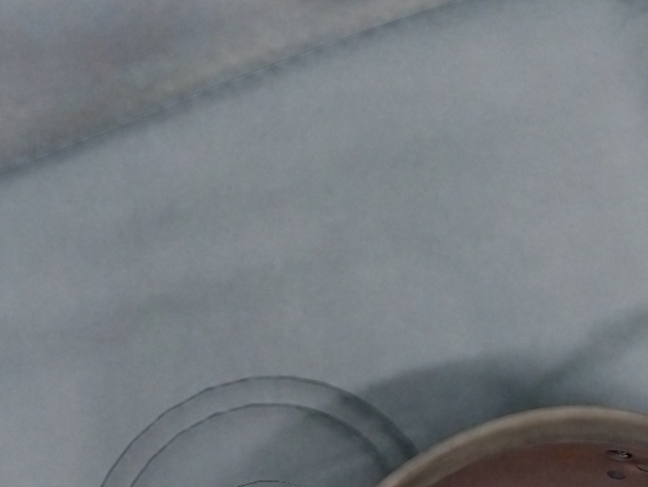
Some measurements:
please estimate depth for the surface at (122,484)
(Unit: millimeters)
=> 193 mm
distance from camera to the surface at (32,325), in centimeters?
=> 18.4 cm
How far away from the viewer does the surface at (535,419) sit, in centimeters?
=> 17.0 cm
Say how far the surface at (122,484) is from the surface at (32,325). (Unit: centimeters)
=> 3.2 cm
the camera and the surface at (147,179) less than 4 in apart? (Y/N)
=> N
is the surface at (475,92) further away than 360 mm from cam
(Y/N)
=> N
